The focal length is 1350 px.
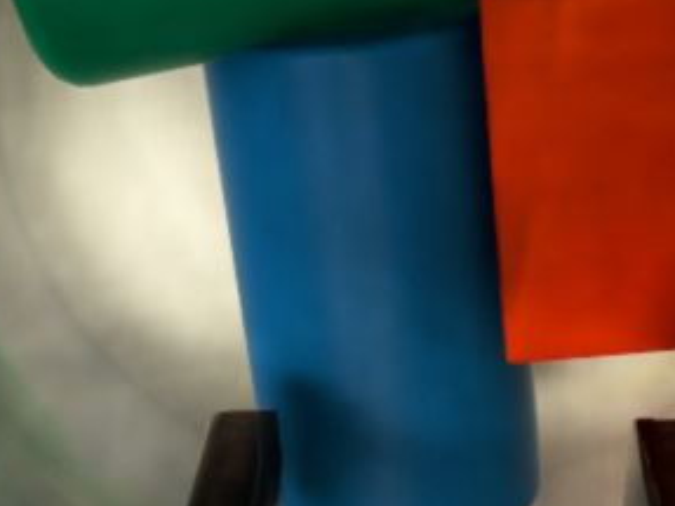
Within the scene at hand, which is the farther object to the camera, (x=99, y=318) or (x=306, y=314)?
(x=99, y=318)

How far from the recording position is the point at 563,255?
0.136 metres

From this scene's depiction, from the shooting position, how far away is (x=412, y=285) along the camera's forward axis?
135mm

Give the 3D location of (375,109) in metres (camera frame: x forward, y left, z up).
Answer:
(0.129, -0.004, 0.014)

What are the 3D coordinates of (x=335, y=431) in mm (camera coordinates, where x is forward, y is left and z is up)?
(142, 0, -19)

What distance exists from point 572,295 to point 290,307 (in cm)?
2.9

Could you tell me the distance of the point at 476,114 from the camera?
0.134m

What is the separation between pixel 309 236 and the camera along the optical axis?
0.135 meters

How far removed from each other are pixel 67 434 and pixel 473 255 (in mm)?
58

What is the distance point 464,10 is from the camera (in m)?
0.136

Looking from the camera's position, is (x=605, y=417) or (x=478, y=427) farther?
(x=605, y=417)

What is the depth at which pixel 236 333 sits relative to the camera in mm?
174

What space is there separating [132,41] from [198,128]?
0.040 metres

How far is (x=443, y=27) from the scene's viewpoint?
130 millimetres

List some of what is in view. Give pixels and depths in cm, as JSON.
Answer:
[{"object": "orange block", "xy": [652, 156], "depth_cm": 13.2}]

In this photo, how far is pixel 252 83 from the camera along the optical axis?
132 millimetres

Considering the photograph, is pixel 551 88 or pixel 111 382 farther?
pixel 111 382

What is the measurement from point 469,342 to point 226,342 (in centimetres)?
4.5
